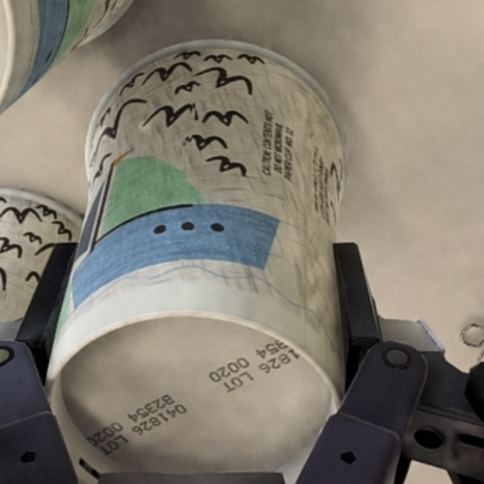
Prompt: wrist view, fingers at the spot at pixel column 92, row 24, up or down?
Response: up

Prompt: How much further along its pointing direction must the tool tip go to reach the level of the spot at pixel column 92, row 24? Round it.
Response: 3 centimetres

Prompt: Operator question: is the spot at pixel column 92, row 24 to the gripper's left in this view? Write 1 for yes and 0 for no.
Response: 1

